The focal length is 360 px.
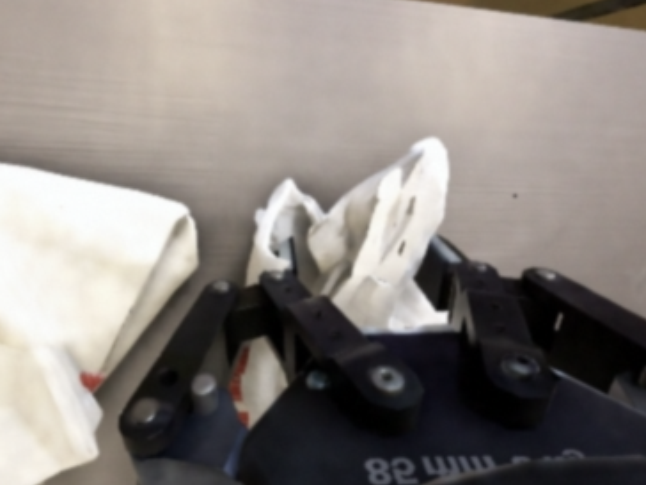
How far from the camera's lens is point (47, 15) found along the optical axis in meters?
0.110

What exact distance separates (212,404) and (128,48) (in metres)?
0.126

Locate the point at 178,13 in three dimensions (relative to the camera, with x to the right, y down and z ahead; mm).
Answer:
(-55, -86, 125)

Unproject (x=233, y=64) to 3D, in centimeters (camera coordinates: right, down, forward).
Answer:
(-3.7, -7.1, 13.8)

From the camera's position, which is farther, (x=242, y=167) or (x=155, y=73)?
(x=242, y=167)

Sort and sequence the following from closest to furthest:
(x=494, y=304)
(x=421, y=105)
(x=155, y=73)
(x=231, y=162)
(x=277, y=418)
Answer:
(x=277, y=418) → (x=494, y=304) → (x=155, y=73) → (x=231, y=162) → (x=421, y=105)

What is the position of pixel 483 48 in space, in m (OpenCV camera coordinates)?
(0.068, -0.087, 0.175)

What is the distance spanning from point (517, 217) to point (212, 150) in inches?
6.49

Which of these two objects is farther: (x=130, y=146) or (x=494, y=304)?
(x=130, y=146)

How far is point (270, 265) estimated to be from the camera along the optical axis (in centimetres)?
12.4

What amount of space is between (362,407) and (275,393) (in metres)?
0.112

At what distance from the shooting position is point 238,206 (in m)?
0.158

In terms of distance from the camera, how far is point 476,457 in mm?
72

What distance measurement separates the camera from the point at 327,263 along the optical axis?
0.150 m

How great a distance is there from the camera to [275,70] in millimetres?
145

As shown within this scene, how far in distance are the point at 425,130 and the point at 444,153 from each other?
0.156 ft

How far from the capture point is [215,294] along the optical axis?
0.111m

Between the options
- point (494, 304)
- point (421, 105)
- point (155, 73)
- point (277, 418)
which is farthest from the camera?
point (421, 105)

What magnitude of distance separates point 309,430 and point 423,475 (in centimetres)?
2.1

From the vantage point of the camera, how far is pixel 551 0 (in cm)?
121.3

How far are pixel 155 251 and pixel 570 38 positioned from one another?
210 millimetres

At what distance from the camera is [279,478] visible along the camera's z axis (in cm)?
6.4

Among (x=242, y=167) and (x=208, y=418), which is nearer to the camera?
(x=208, y=418)
